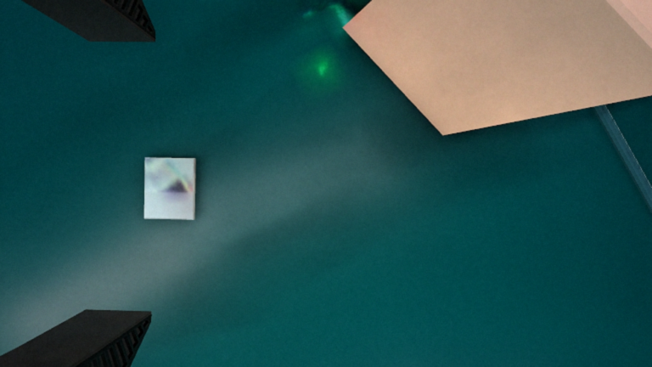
Input: How far from the camera would you say the small whitish rectangle located at (170, 189) is? No need to be exact.
Output: 24 centimeters.
Input: Camera-to-surface at (263, 266) range? No need to be exact.
Output: 24 centimeters.
Input: What's the camera's distance to the surface at (541, 251)? No need to be exact.
Output: 24 centimeters.
Input: Estimate how far from the lens the surface at (571, 124) is. No need to be exact.
Output: 24 centimeters.
Input: In the actual world, the small whitish rectangle located at (170, 189) is how far from the surface at (381, 31)? No need to be exact.
Output: 14 centimeters.
Input: What's the camera depth reading for the surface at (381, 31)? No need to be exact.
Output: 21 centimeters.
Input: What's the distance to the surface at (592, 189) from the camera position? No need to be exact.
Output: 24 centimeters.
Input: How far is the surface at (592, 189) to the surface at (571, 124)? No need to be exact.
Output: 4 centimeters.
